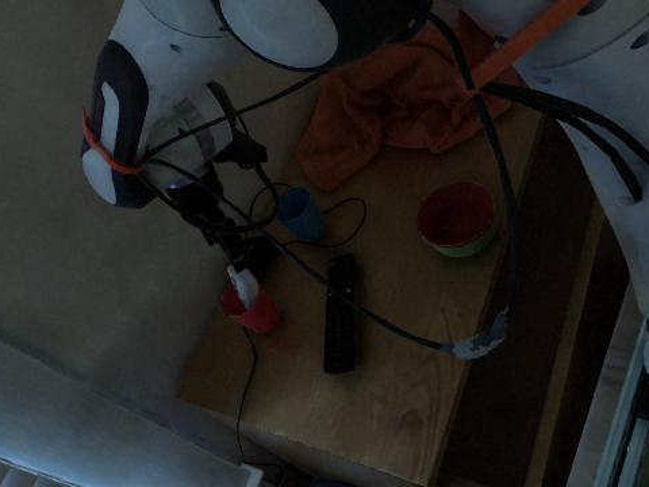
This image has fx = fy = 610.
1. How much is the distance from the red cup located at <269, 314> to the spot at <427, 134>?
Approximately 42 centimetres
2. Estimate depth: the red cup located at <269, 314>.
Approximately 101 centimetres
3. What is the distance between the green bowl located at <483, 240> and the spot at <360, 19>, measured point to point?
Approximately 65 centimetres
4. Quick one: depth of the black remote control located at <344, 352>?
Approximately 92 centimetres
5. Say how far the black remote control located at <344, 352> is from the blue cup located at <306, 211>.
Approximately 26 centimetres
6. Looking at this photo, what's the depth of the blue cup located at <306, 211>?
Approximately 104 centimetres
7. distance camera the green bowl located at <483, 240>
Approximately 91 centimetres
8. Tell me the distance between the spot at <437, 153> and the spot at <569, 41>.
Approximately 77 centimetres
